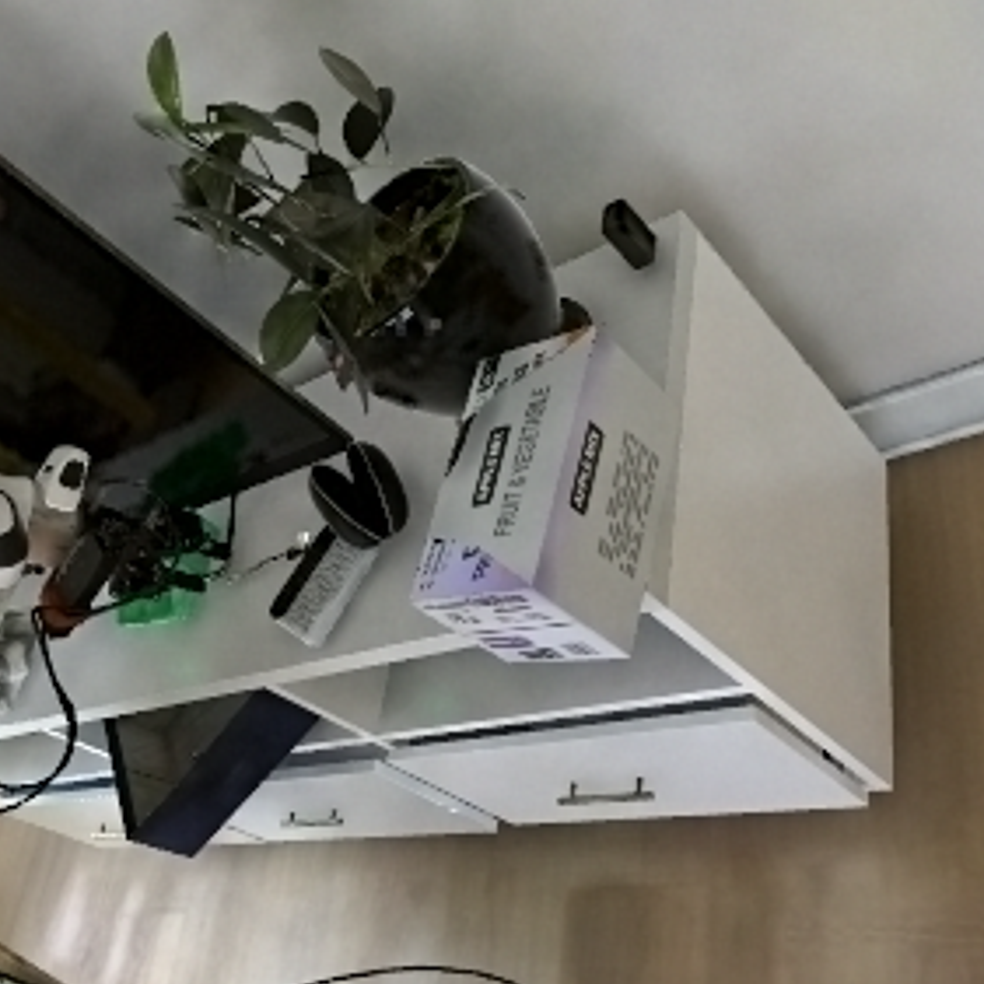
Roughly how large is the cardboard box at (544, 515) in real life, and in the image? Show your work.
True size ≈ 29.9 cm
Edge pixels: (513, 661), (584, 329)
Apparent size = sqrt((584 - 513)^2 + (661 - 329)^2) = 340 px
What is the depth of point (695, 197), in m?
1.25
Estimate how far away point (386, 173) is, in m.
1.29
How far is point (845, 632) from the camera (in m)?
1.26
